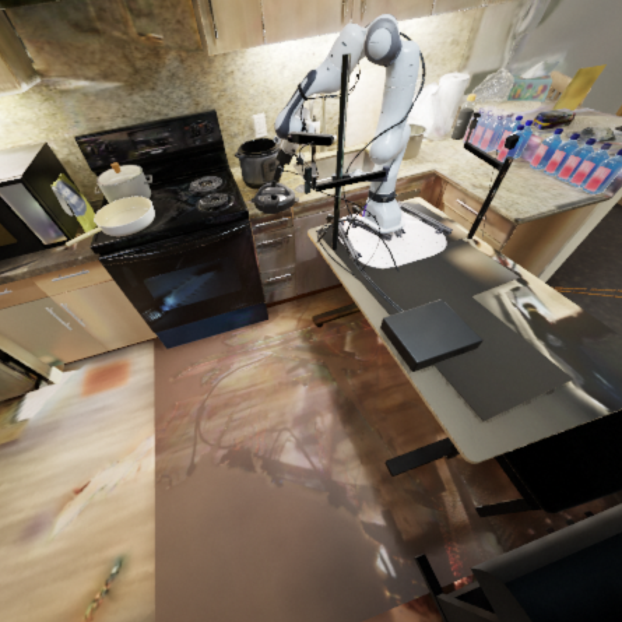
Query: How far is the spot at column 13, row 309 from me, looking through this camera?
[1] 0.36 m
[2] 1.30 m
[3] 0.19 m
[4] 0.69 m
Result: 2
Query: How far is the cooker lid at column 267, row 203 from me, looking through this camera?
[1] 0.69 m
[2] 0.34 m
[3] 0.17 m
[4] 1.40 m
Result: 4
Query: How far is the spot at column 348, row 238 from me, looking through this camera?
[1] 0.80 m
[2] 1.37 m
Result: 2
